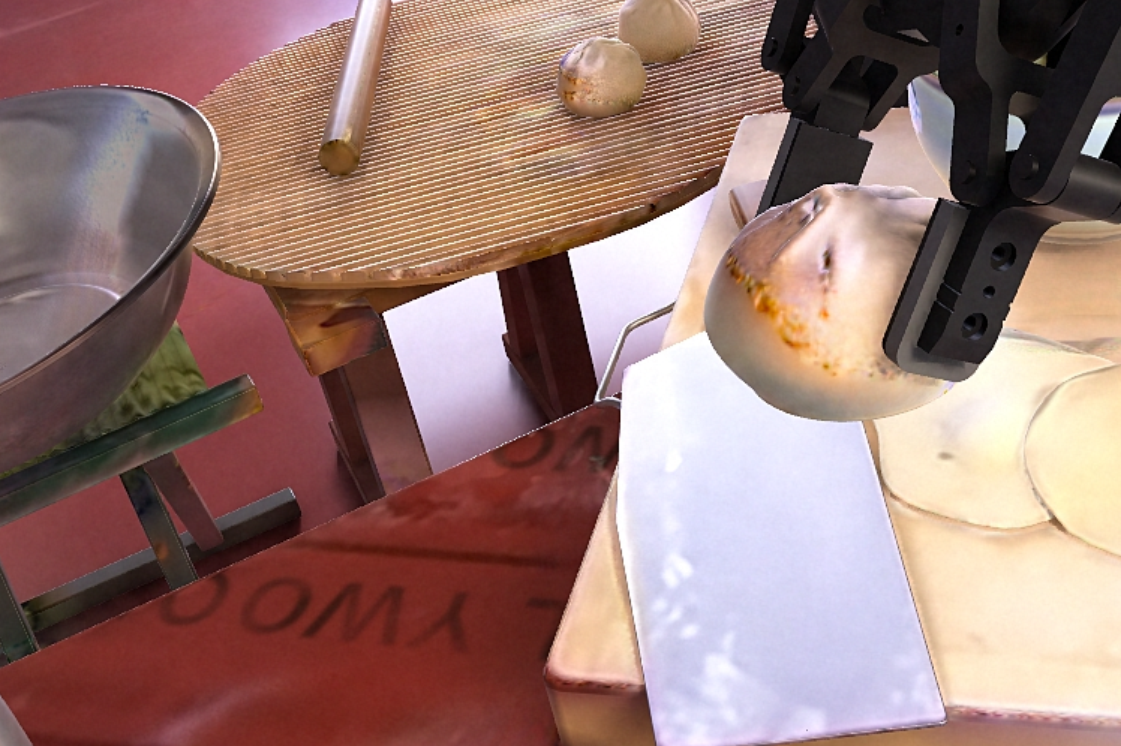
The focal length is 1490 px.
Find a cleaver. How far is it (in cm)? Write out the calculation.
Pixel: (735, 589)
Endpoints: (623, 564), (890, 516)
Span in the image = √((890 − 623)² + (564 − 516)²) = 271 px
Physical span ≈ 9.3 cm
Distance = focal length × physical span / span in the image = 1490 × 9.3 / 271 = 51.1 cm
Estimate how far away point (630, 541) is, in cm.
52.3
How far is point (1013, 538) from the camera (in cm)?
49.7
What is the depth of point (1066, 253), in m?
0.631
